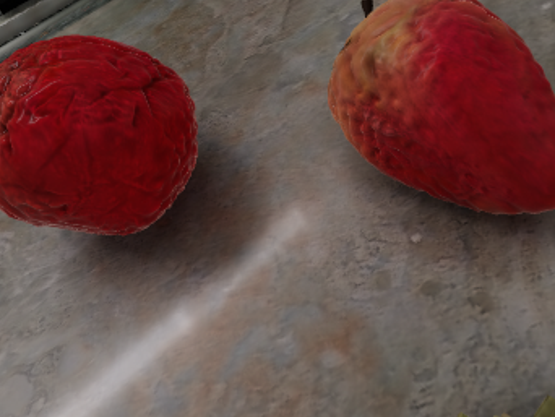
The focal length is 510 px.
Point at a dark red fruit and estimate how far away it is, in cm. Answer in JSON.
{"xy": [112, 125], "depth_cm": 14.1}
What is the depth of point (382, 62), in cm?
13.8
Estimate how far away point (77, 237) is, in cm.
18.6
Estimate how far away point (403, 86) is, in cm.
13.5
